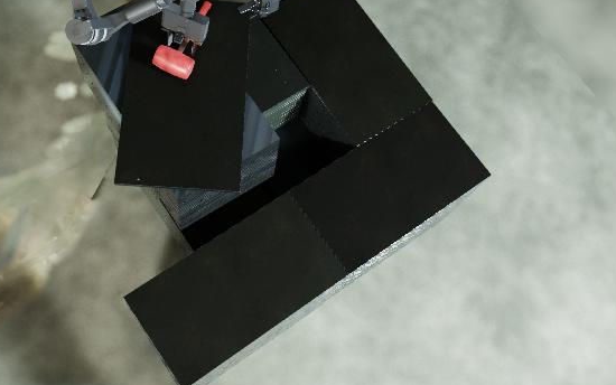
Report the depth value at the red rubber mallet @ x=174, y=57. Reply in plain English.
I'd estimate 2.31 metres.
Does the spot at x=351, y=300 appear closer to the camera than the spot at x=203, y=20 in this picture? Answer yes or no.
no
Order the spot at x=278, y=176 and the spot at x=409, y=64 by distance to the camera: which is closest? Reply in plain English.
The spot at x=278, y=176, it seems.
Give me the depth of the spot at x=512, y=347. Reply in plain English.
The spot at x=512, y=347 sits about 3.18 metres away.
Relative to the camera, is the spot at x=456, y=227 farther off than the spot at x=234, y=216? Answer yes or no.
yes
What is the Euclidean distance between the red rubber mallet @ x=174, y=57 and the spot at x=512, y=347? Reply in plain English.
Approximately 1.93 metres.
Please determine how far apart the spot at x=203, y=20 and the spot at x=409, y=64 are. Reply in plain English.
About 1.56 metres, straight-line.
